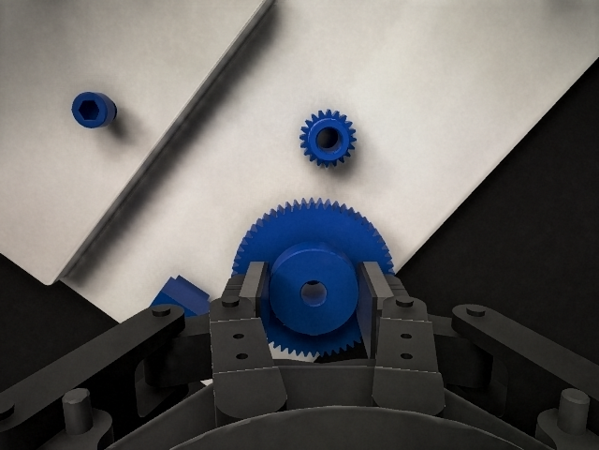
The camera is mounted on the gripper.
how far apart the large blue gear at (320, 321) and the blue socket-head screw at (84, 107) 11 centimetres.
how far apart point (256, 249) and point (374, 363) 8 centimetres.
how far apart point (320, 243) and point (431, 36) 9 centimetres.
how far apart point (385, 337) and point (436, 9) 14 centimetres.
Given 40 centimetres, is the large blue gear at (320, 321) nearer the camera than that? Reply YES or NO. YES.
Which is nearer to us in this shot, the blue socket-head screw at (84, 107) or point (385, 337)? Point (385, 337).
